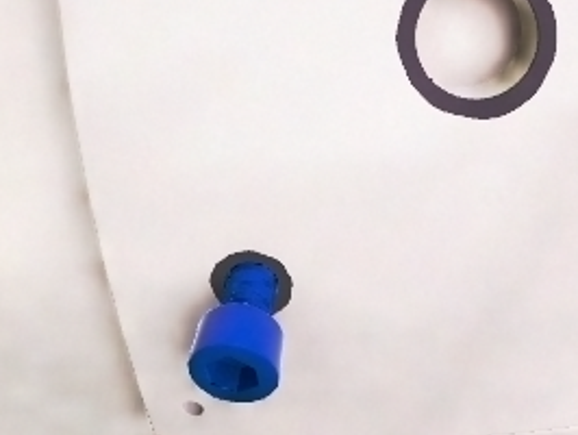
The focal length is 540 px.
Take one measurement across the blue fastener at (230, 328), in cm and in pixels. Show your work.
Actual size ≈ 1.2 cm
Edge pixels: (200, 321), (284, 342)
Size in the image = √((284 - 200)² + (342 - 321)²) = 87 px
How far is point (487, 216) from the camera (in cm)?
7.8
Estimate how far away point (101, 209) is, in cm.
7.8
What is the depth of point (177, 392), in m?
0.09
